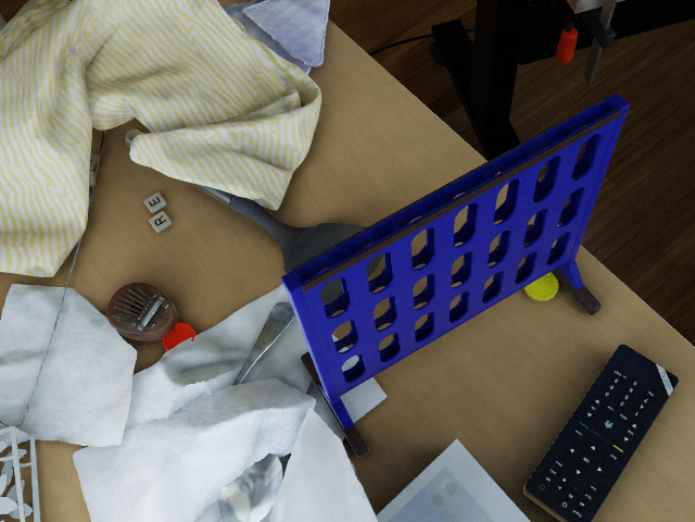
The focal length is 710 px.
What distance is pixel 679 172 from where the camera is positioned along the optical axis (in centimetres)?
159.0

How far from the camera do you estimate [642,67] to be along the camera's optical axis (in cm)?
173.8

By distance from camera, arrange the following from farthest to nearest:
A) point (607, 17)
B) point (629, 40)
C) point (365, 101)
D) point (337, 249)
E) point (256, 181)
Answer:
point (629, 40) → point (607, 17) → point (365, 101) → point (256, 181) → point (337, 249)

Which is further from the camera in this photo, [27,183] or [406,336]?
[27,183]

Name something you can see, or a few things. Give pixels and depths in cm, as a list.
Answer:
- white napkin (80, 352): 68.4 cm
- small wooden kalimba (134, 302): 69.1 cm
- metal spoon (248, 496): 61.0 cm
- black remote control (602, 443): 58.4 cm
- white floral box (23, 509): 59.2 cm
- metal utensil (270, 327): 67.9 cm

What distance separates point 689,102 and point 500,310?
127.6 centimetres

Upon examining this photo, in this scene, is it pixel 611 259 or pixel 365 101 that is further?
pixel 611 259

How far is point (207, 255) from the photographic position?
0.731m

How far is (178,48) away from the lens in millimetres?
800

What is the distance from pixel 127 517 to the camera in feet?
1.963

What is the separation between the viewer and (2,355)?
69.4cm

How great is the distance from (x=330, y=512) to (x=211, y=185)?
0.350 meters

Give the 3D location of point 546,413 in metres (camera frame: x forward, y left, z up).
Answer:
(0.625, -0.176, -0.135)

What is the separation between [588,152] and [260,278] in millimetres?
342

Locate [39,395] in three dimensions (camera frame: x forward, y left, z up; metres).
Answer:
(0.673, 0.293, -0.128)

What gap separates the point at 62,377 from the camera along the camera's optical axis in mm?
679

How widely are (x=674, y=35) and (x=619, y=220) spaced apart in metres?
0.578

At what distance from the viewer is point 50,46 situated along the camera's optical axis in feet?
2.336
